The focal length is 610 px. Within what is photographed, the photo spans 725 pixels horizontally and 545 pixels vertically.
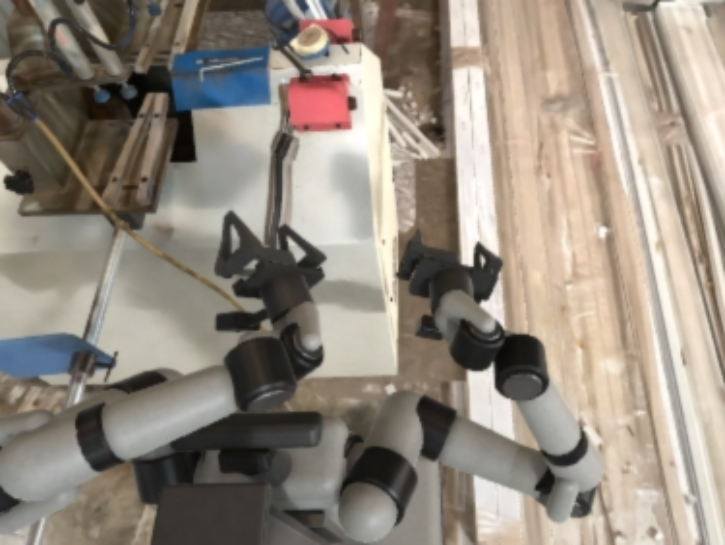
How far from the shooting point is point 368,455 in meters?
0.850

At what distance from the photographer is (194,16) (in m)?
1.335

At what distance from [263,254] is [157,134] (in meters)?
0.551

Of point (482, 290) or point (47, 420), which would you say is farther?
point (482, 290)

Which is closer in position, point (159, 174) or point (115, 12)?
point (159, 174)

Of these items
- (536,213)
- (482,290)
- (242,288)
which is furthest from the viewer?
(536,213)

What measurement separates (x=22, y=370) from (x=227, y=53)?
26.08 inches

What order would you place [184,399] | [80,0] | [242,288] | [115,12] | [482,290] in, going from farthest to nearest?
[115,12], [80,0], [482,290], [242,288], [184,399]

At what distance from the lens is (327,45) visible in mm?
1123

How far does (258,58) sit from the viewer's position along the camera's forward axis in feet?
3.776

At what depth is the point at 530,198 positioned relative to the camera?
2.120 metres

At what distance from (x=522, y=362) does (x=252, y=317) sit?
0.338m

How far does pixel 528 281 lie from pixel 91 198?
1.334m

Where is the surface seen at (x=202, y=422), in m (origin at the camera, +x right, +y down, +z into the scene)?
(-0.157, 0.148, 0.624)

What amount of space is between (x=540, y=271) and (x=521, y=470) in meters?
1.180

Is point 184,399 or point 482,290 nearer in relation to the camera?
point 184,399

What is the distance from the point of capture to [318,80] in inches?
44.72

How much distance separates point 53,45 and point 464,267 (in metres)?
0.667

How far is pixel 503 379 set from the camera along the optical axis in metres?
0.699

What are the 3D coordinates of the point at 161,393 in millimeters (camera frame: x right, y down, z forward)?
(-195, 118, 620)

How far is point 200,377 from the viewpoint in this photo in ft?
2.053

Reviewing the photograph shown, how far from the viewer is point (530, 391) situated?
27.55 inches

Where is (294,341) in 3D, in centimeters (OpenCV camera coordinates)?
(-7.2, 7.4, 67.2)
